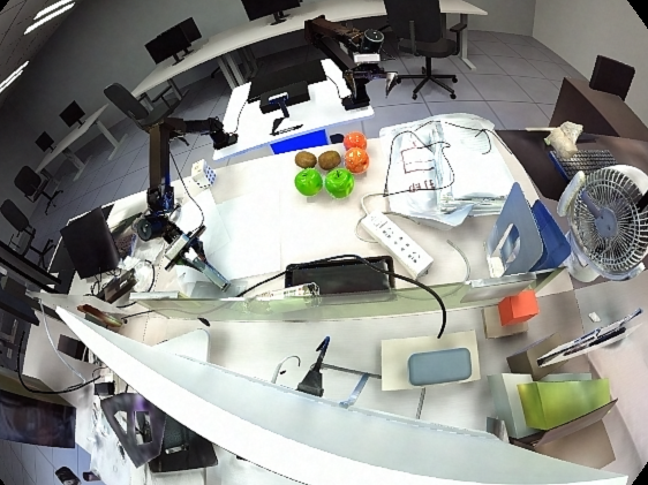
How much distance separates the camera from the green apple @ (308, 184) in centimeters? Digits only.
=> 73.0
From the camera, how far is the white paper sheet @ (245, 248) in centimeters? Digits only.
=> 74.6
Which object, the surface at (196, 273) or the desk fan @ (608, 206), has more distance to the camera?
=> surface at (196, 273)
